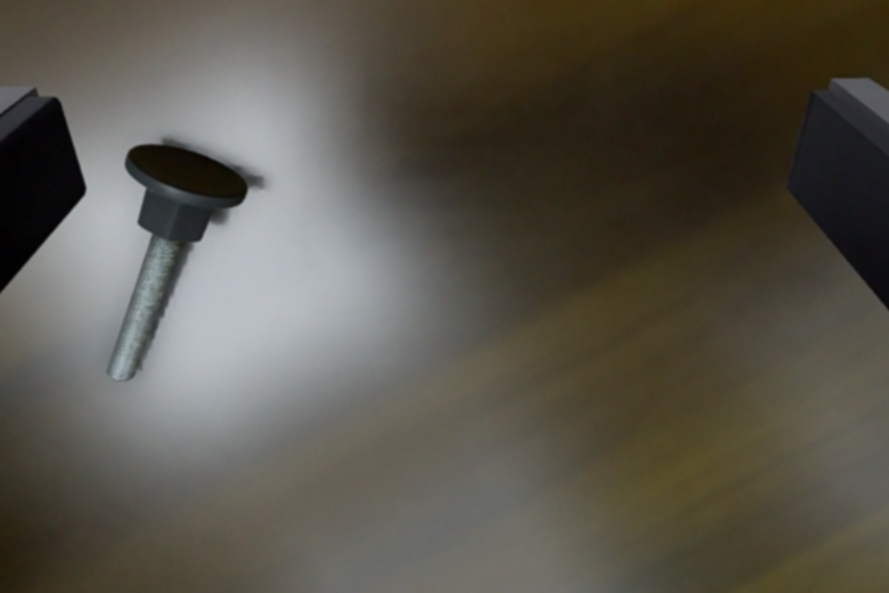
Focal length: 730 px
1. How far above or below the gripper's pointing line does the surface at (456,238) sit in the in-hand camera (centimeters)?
Jog 11.2 centimetres down.
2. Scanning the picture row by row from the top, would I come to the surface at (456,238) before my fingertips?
No.
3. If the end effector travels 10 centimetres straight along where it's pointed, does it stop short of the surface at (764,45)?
yes
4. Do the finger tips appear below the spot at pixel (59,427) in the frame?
No.
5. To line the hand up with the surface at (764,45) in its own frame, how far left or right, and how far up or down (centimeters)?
The gripper should go 12.2 centimetres to the right and 5.1 centimetres down.
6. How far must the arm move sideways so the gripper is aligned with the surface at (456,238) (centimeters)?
Approximately 0.6 centimetres to the right.
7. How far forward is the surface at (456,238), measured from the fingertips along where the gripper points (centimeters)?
About 15.3 centimetres along the axis.
